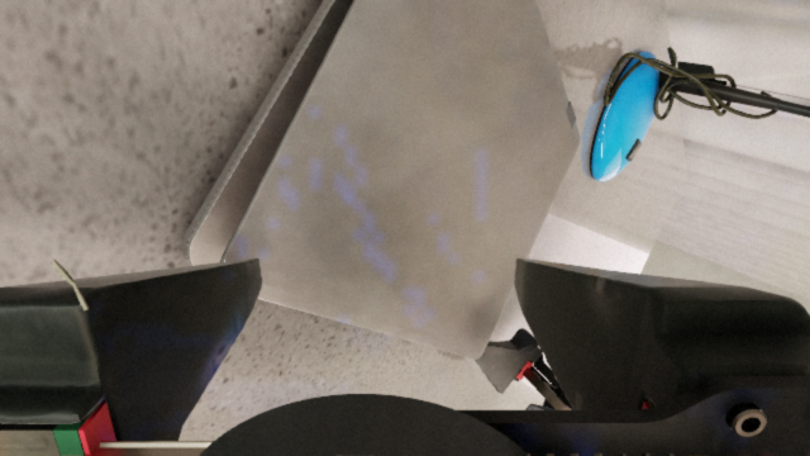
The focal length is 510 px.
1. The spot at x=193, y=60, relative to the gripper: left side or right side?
For the spot at x=193, y=60, it's left.
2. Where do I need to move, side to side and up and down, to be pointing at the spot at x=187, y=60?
The offset is 67 millimetres left and 64 millimetres up.
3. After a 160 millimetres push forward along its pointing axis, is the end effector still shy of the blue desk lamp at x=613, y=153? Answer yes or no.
yes
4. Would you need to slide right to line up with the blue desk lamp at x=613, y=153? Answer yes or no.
yes
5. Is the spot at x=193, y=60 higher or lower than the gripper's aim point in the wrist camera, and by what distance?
Around 64 millimetres up, I think.
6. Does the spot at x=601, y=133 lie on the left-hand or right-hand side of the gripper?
Right, I think.
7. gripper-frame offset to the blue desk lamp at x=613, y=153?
Using the gripper's own axes, the move from the fingertips to the blue desk lamp at x=613, y=153 is 222 millimetres right, 47 millimetres down and 372 millimetres forward.
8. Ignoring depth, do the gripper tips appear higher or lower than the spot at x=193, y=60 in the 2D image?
In the 2D image, the gripper tips appear lower than the spot at x=193, y=60.
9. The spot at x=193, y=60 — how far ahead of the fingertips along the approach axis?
That'd be 26 millimetres.
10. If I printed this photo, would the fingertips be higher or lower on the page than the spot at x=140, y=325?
In the photo, the fingertips appear higher than the spot at x=140, y=325.
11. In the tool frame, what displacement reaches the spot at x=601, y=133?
The hand-frame displacement from the fingertips to the spot at x=601, y=133 is 203 millimetres right, 23 millimetres down and 360 millimetres forward.
